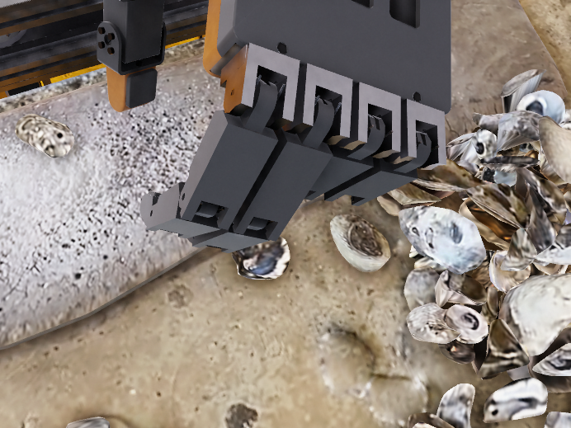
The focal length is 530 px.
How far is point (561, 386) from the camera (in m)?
0.406
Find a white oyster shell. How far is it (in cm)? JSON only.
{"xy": [427, 223], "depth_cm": 41.9}
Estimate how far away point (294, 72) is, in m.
0.230
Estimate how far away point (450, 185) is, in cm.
45.0
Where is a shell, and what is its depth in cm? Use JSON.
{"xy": [511, 400], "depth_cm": 40.4}
